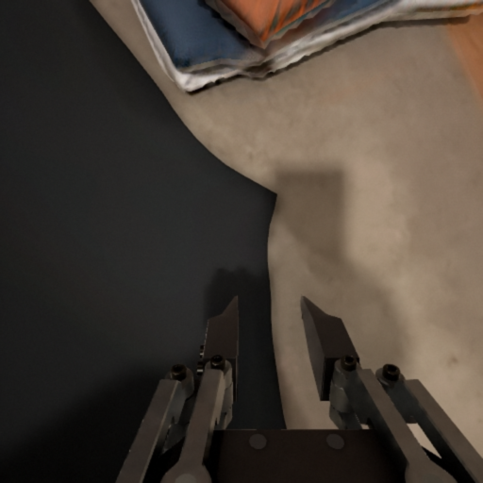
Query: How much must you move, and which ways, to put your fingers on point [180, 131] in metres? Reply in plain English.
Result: 0.053m left, 0.085m up and 0.063m forward in the gripper frame.
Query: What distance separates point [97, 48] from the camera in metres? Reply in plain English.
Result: About 0.213m.
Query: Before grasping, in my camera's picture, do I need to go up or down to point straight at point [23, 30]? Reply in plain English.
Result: Go up.
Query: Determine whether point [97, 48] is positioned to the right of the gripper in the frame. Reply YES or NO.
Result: NO
